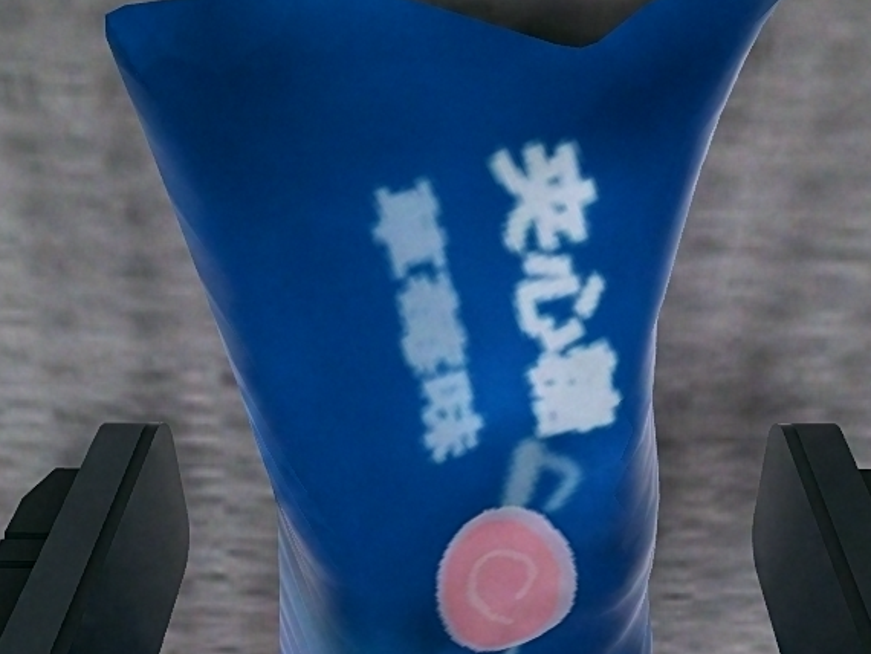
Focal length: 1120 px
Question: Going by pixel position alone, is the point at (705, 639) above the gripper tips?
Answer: No

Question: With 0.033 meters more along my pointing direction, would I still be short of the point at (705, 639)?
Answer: No

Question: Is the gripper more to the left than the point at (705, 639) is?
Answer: Yes

